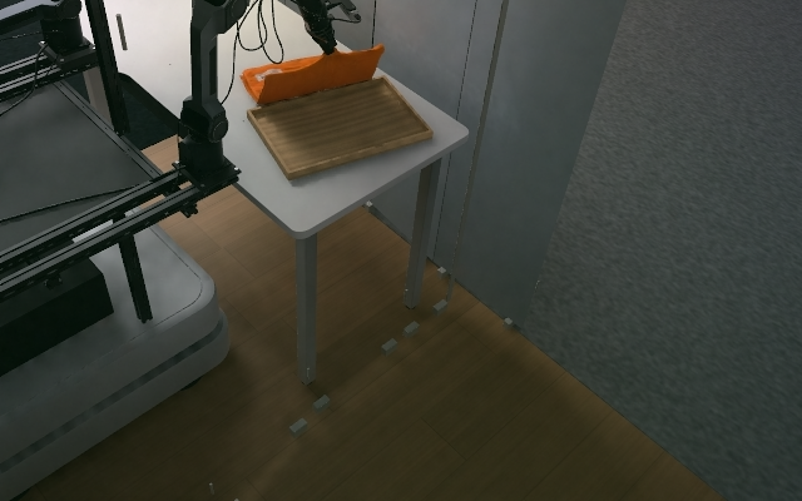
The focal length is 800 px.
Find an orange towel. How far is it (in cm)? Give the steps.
Pixel: (341, 72)
Edges: (245, 89), (380, 57)
Size in the image = sqrt((380 - 245)^2 + (89 - 57)^2) = 139 px
Actual size ≈ 38.6 cm
Depth = focal length * actual size / size in the image = 800 * 38.6 / 139 = 222.2 cm
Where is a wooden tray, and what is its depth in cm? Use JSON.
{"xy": [411, 110], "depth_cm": 213.6}
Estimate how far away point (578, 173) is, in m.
3.204
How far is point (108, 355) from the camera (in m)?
2.030
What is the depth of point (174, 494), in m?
2.159
